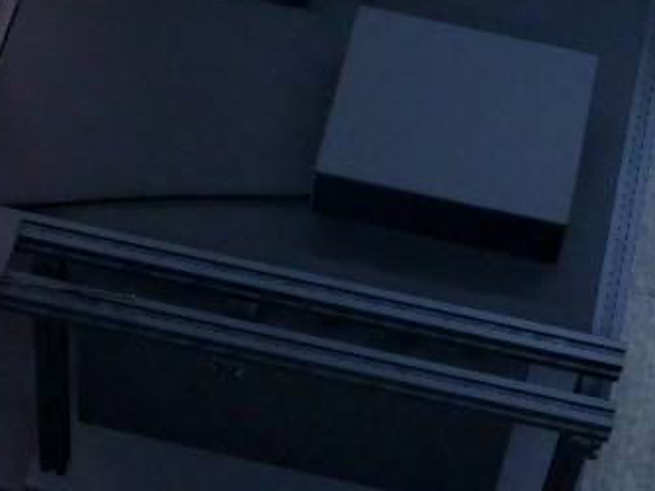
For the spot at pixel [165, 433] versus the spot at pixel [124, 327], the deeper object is the spot at pixel [165, 433].
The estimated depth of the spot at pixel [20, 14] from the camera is 2.53m.
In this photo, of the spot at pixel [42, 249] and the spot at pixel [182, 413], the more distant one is the spot at pixel [182, 413].
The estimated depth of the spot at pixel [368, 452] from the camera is 2.69m.
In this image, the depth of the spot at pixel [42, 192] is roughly 2.40m.
